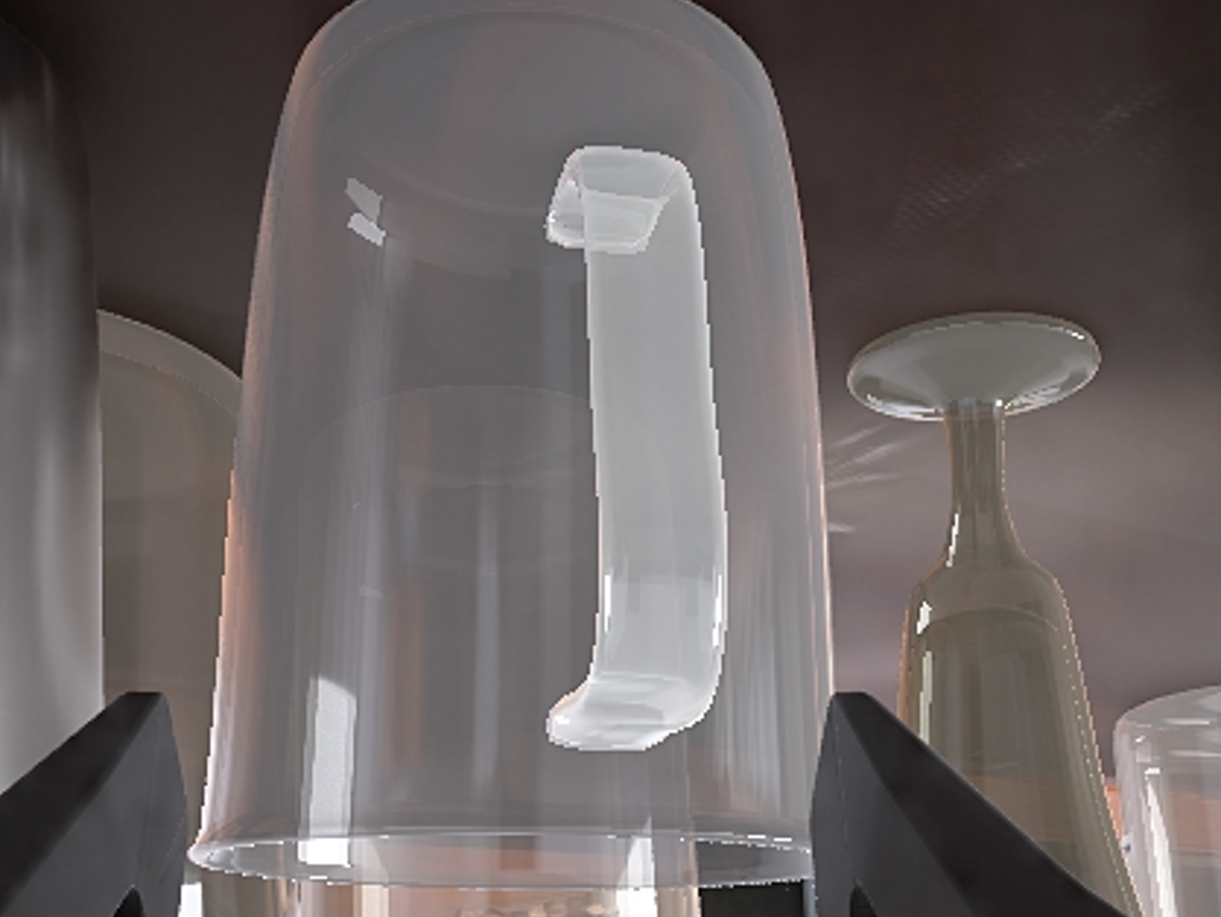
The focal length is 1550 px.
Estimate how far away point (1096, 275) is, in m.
0.235
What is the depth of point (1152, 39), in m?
0.177
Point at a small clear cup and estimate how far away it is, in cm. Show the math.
Position in the image: (533, 159)
Edge pixels: (239, 402), (823, 464)
Size in the image = √((823 − 239)² + (464 − 402)²) = 587 px
Real size ≈ 6.0 cm
Depth = focal length × real size / size in the image = 1550 × 6.0 / 587 = 15.8 cm
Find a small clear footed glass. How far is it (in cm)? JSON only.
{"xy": [1012, 681], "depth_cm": 23.6}
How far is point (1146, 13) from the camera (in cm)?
17.2
